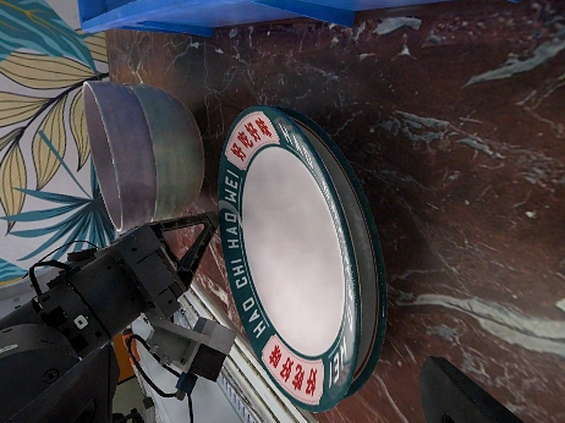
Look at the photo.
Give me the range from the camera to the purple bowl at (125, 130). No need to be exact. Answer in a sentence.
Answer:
It's 26 centimeters away.
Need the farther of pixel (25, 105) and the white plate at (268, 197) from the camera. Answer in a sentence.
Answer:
Pixel (25, 105), it's more distant.
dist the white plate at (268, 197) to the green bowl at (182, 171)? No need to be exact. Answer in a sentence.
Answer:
That's roughly 10 centimeters.
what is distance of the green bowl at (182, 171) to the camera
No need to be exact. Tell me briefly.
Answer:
About 29 centimeters from the camera.
